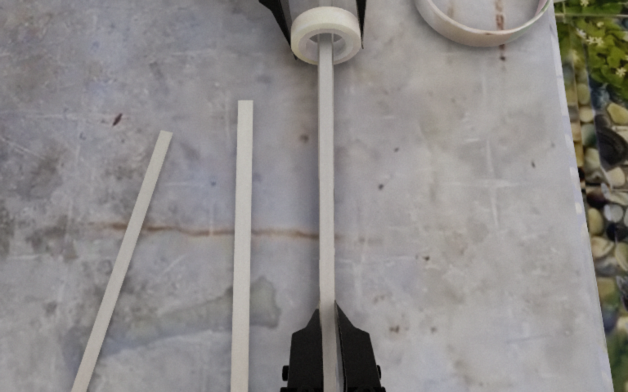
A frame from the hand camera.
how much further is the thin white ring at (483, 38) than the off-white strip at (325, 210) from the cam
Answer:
about 38 millimeters
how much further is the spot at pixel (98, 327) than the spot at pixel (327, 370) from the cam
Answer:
about 27 millimeters
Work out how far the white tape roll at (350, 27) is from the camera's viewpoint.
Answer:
about 187 millimeters
